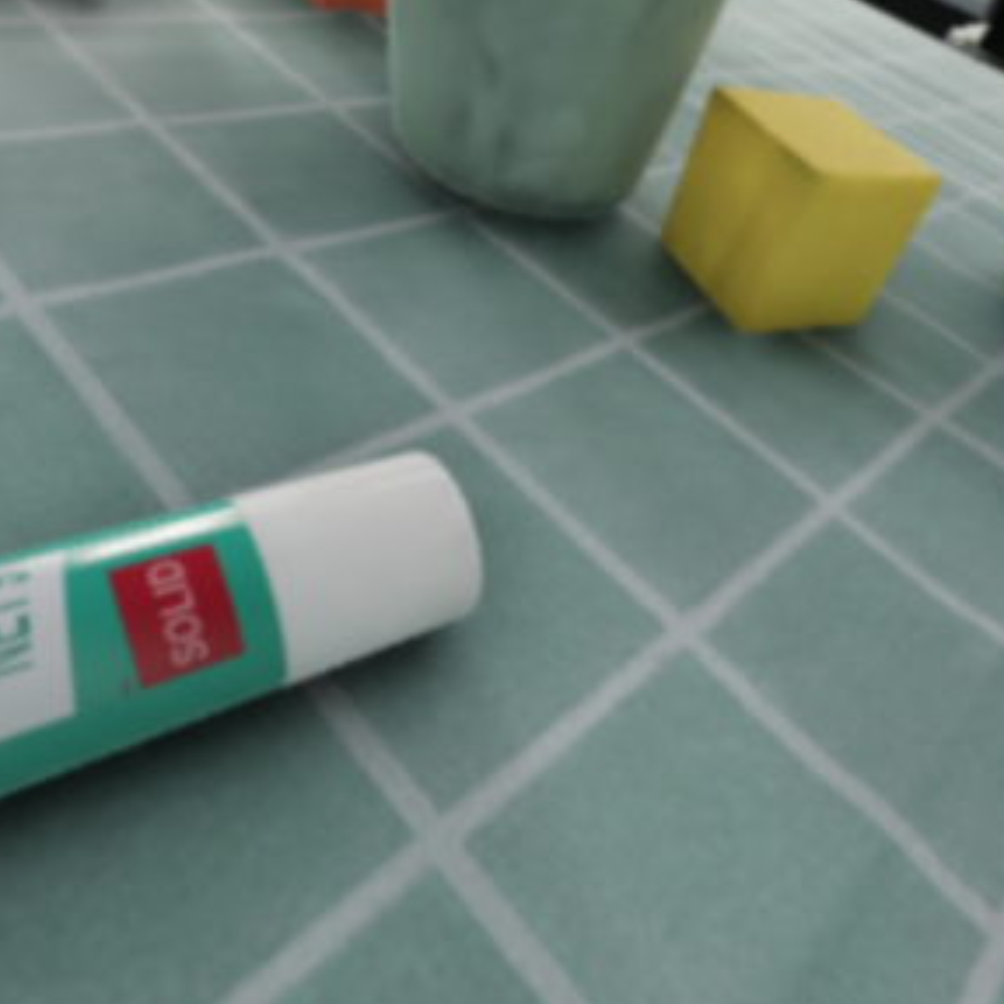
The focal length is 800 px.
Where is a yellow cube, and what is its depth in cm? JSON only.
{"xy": [816, 232], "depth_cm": 14.7}
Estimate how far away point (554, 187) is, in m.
0.160
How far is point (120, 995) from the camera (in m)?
0.063
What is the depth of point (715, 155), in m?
0.158
